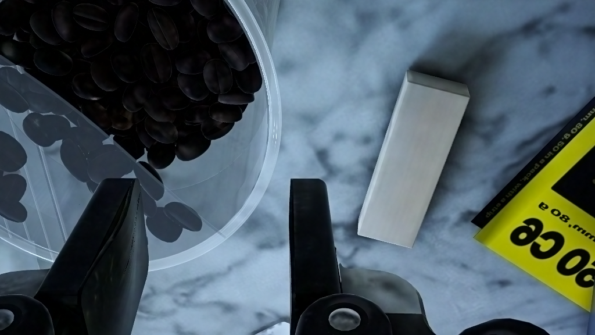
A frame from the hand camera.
Right now, the point at [324, 171] is 16.8 centimetres from the gripper tips.
In the pointing direction, the distance still to close between the jaws and the point at [420, 81] is 13.4 centimetres.
The side offset from the fingertips to the wooden block at [407, 203] works out to 6.2 centimetres right.
In the pointing direction, the distance still to close between the jaws and the wooden block at [407, 203] is 13.2 centimetres.
With respect to the fingers, the point at [420, 81] is located on the right.
The lateral correction needed for the point at [289, 127] is to the right.
Counting only the direction the gripper points, the point at [289, 127] is ahead of the jaw tips by 15.2 centimetres.
